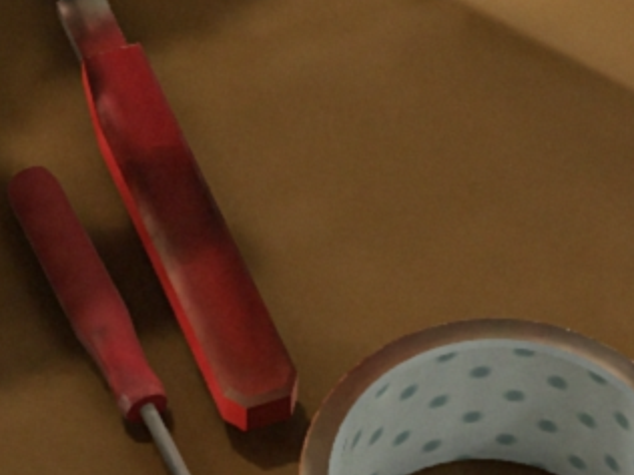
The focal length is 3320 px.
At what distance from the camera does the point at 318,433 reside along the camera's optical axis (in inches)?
31.93

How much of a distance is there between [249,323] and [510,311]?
7.7 cm

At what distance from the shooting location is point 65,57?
3.106 ft

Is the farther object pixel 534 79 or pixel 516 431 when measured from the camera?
pixel 534 79

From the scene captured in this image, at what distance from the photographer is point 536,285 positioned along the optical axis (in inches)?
35.60

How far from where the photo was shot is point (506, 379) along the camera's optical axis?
84.0 centimetres

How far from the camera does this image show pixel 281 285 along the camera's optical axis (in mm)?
901

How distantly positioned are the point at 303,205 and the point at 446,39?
74 millimetres

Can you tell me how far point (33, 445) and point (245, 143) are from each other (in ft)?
0.382

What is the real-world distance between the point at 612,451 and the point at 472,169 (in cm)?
11.7

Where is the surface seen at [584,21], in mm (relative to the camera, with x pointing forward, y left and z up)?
(958, -77, 63)

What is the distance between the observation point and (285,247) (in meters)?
0.909

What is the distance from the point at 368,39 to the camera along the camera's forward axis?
955 mm

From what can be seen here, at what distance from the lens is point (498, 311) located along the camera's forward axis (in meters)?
0.898

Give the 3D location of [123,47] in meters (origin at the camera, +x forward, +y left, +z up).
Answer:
(0.931, 0.054, 0.053)
